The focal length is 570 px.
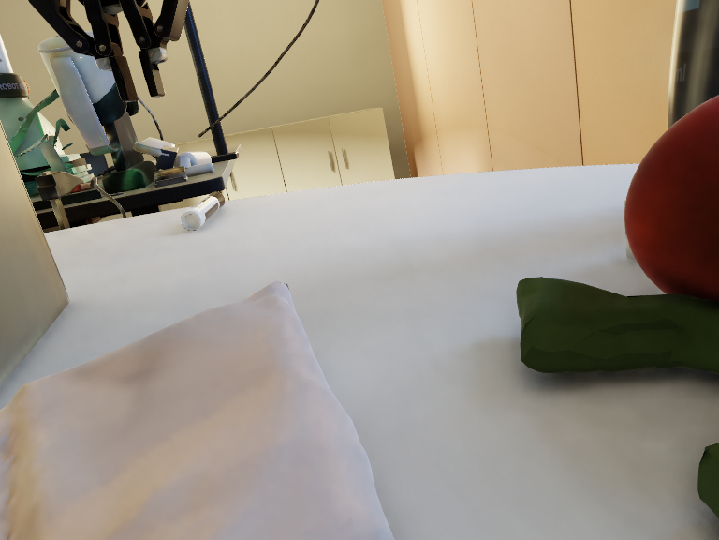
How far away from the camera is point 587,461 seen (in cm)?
12.3

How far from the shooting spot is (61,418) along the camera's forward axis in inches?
4.81

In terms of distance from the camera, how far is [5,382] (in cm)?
24.5

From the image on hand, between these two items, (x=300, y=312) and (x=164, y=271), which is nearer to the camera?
(x=300, y=312)

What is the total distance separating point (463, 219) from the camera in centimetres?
36.6

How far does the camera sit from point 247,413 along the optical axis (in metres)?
0.103

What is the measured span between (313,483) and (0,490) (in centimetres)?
6.3

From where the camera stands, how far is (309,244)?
38.4 centimetres

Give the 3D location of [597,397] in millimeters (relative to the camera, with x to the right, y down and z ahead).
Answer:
(63, 34, 145)

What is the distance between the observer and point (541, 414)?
0.471 feet

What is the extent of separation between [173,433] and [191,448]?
0.011 metres

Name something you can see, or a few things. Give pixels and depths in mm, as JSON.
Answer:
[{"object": "small metallic block", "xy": [170, 173], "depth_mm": 834}]

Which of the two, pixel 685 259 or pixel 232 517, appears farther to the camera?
pixel 685 259

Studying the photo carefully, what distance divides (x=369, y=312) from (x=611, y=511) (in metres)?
0.141

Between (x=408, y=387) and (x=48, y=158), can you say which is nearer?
(x=408, y=387)

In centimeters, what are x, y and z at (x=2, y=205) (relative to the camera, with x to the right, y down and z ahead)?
(-17.5, -3.2, 29.5)

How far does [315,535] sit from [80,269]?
43.1 cm

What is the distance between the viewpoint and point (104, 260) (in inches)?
18.42
